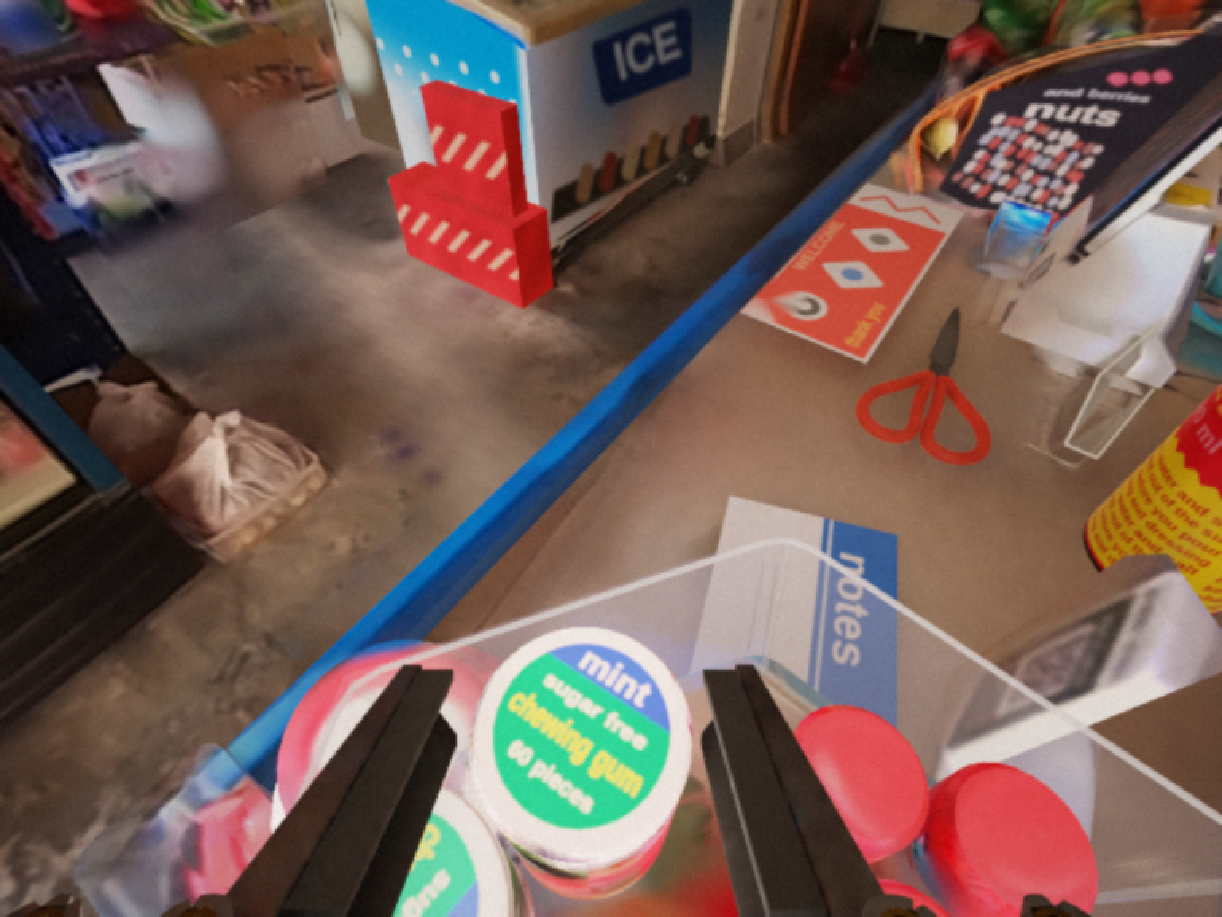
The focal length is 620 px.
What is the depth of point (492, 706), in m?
0.146
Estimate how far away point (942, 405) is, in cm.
58.1
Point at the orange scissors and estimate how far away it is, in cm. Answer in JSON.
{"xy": [945, 343], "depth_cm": 64.2}
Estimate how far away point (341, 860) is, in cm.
9.0
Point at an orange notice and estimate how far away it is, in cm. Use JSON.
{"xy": [864, 236], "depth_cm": 79.2}
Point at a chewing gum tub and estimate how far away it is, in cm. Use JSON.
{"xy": [578, 704], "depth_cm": 14.6}
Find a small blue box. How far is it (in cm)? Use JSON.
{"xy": [1011, 226], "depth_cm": 73.4}
